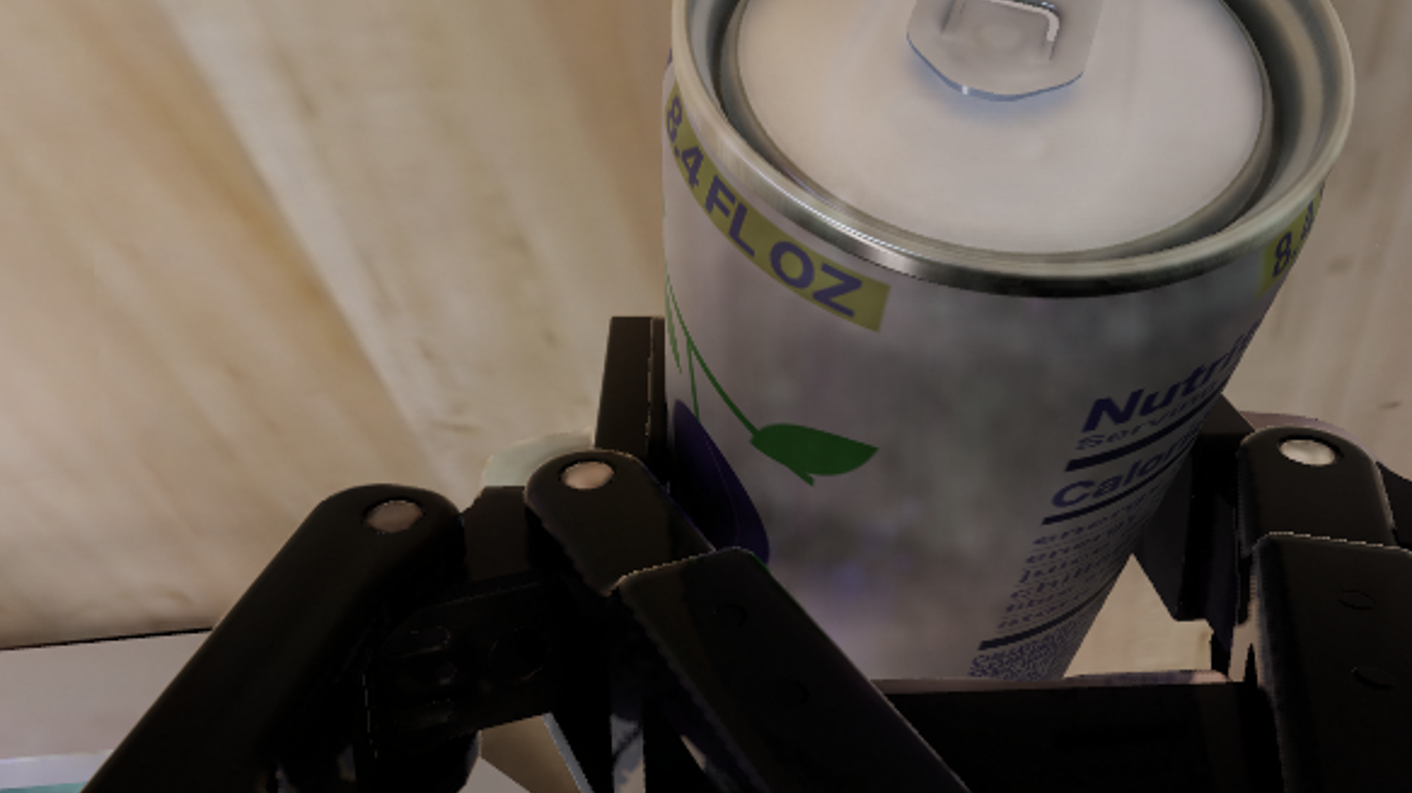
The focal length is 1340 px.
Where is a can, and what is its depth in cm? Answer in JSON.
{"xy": [975, 305], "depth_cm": 9.0}
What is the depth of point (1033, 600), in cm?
12.4
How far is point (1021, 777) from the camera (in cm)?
8.9
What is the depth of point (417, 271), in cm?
21.3
